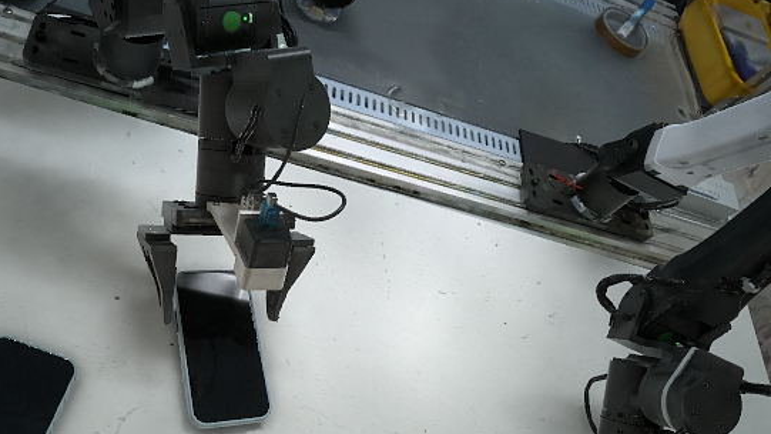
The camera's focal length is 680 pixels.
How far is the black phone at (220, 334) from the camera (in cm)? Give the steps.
Real size ≈ 14.3 cm
Edges: (212, 271), (232, 419)
Apparent size = √((232 - 212)² + (419 - 271)²) = 149 px
Distance from the camera = focal length · real size / apparent size = 680 · 14.3 / 149 = 65.3 cm
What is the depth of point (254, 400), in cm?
60.5
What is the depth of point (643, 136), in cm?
77.9
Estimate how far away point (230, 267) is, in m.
0.669
